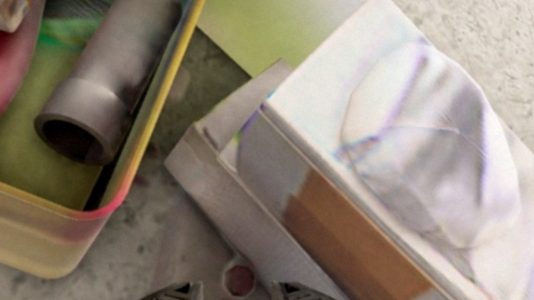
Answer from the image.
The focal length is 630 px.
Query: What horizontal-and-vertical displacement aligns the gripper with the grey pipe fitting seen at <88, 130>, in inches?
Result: left 1.8 / up 0.5
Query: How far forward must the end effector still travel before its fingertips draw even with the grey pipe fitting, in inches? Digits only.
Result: 2.8
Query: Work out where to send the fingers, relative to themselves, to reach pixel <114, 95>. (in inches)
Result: left 1.6 / up 0.8 / forward 3.2
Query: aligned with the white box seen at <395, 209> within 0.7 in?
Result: No
